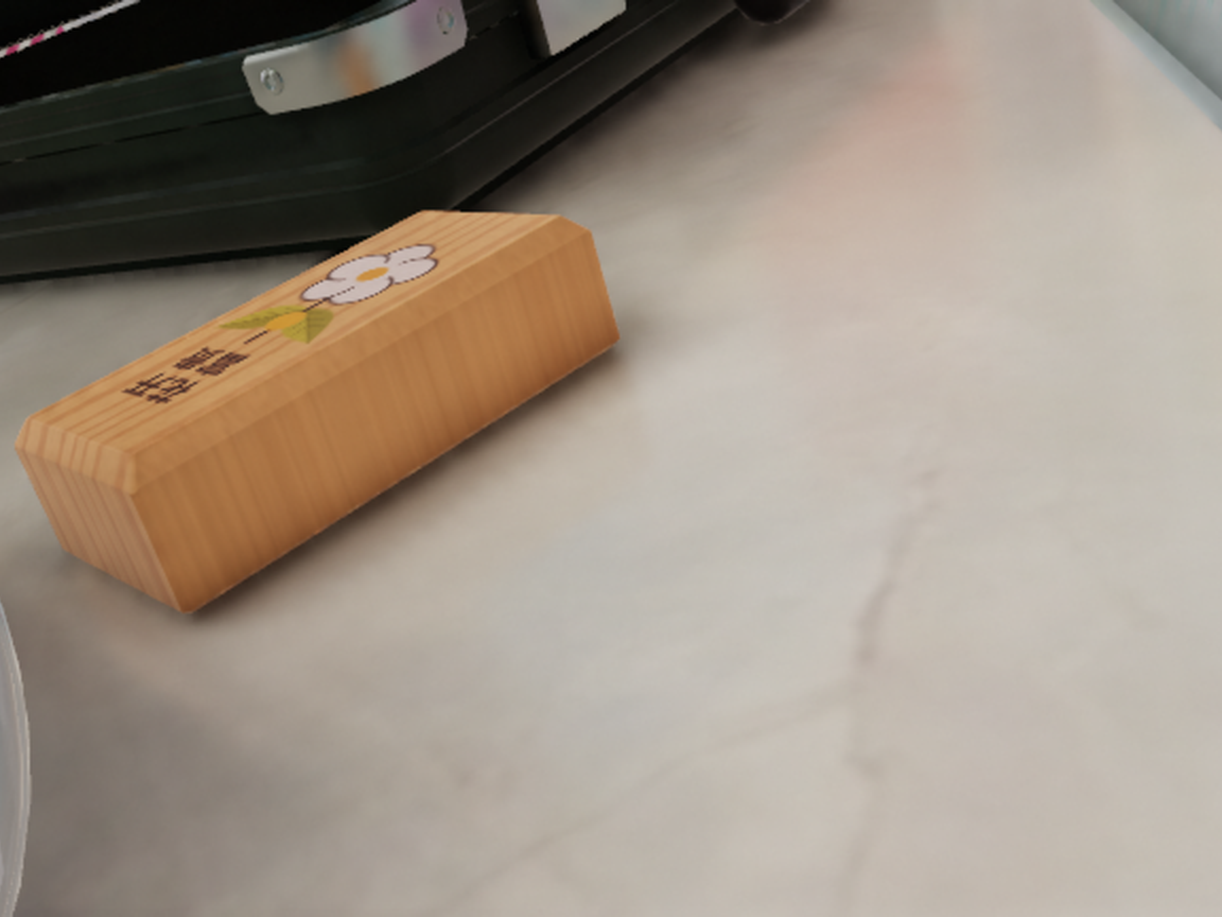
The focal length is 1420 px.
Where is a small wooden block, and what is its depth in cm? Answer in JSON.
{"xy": [208, 444], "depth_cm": 13.2}
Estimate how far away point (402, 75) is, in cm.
21.1
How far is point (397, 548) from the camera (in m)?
0.134
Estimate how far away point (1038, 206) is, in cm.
16.0
